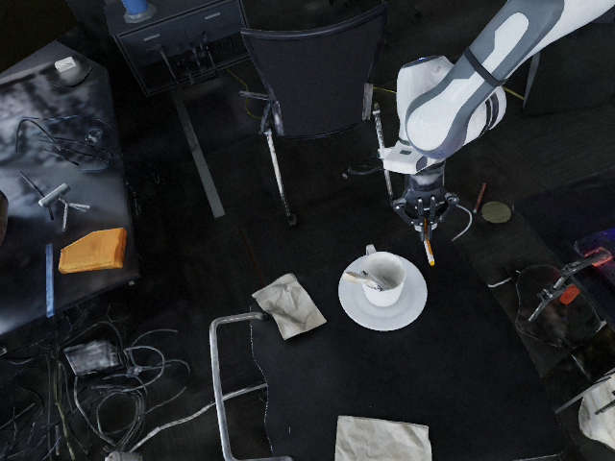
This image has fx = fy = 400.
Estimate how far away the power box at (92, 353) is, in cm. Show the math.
Physical size ≈ 14.2 cm
Endpoints: (89, 341), (99, 376)
Apparent size = sqrt((99 - 89)^2 + (376 - 341)^2) = 36 px
Depth = focal length * physical size / apparent size = 400 * 14.2 / 36 = 157.8 cm
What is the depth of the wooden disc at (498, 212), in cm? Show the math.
Physical size ≈ 12.4 cm
Endpoints: (481, 212), (510, 212)
Apparent size = 510 - 481 = 29 px
Depth = focal length * physical size / apparent size = 400 * 12.4 / 29 = 171.0 cm
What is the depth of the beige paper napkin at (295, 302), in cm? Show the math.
Physical size ≈ 9.4 cm
Endpoints: (274, 318), (308, 294)
Apparent size = sqrt((308 - 274)^2 + (318 - 294)^2) = 42 px
Depth = focal length * physical size / apparent size = 400 * 9.4 / 42 = 89.5 cm
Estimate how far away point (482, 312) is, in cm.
81.9
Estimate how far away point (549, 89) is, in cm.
200.6
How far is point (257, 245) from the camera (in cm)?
188.6
